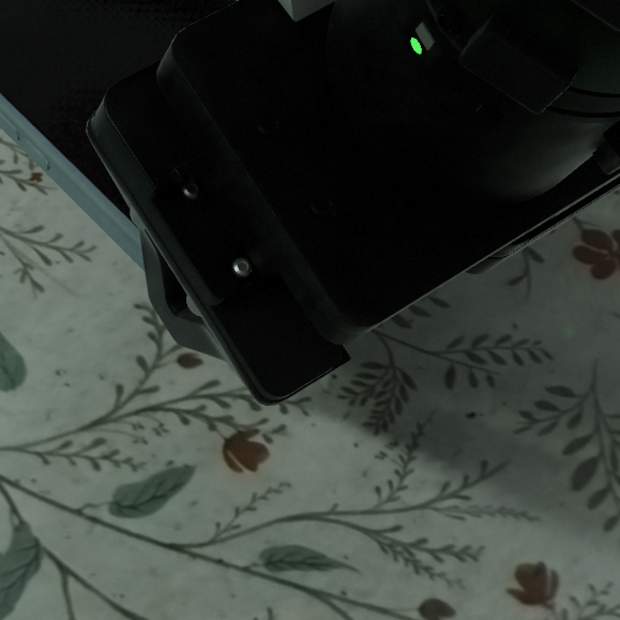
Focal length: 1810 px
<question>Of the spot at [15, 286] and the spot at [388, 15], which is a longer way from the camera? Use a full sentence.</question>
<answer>Of the spot at [15, 286] and the spot at [388, 15], the one farther from the camera is the spot at [15, 286].</answer>
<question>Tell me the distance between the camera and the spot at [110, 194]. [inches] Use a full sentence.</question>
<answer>The depth of the spot at [110, 194] is 17.4 inches.</answer>
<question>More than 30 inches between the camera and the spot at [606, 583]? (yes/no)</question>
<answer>No.</answer>
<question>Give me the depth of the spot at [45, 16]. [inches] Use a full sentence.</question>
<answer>Along the camera's viewing axis, the spot at [45, 16] is 19.1 inches out.</answer>
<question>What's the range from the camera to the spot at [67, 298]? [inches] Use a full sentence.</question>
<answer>In this image, the depth of the spot at [67, 298] is roughly 19.6 inches.</answer>
